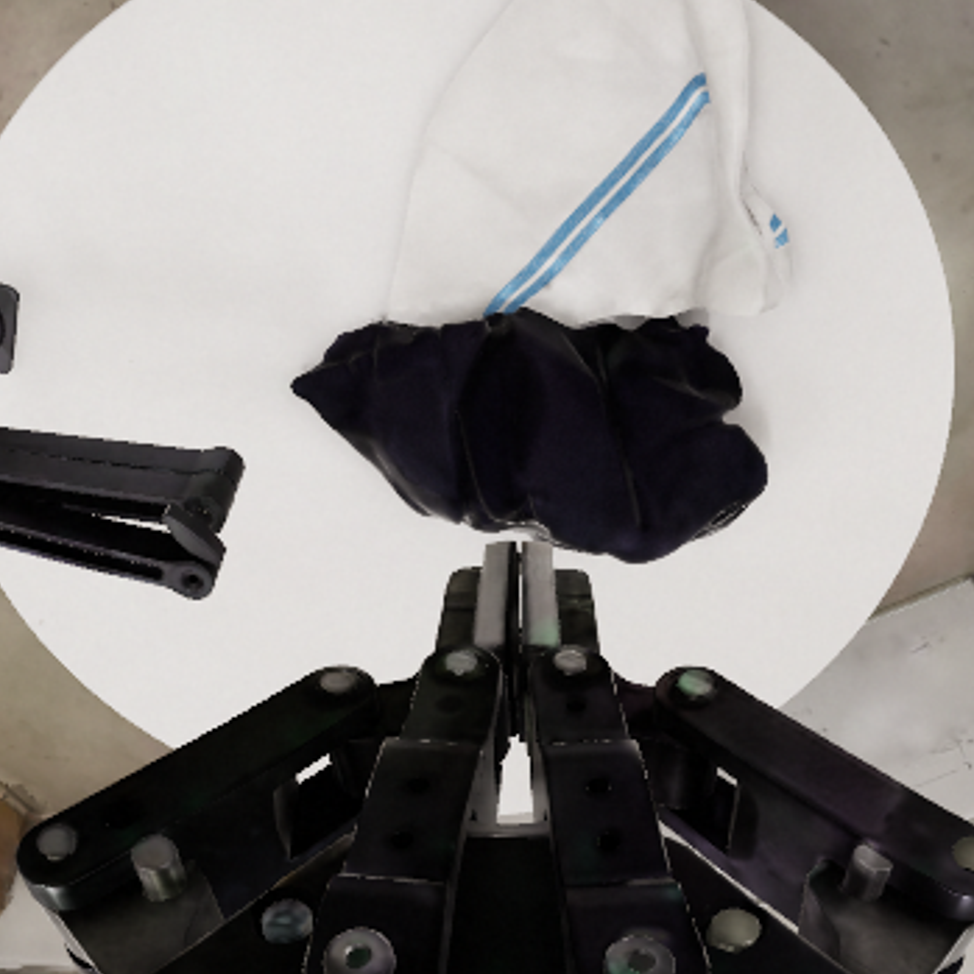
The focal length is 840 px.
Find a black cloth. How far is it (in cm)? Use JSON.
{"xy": [587, 470], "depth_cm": 53.8}
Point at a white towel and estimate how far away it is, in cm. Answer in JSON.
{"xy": [540, 138], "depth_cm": 51.9}
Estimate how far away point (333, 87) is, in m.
0.511
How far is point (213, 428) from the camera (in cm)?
62.2
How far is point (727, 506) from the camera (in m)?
0.584
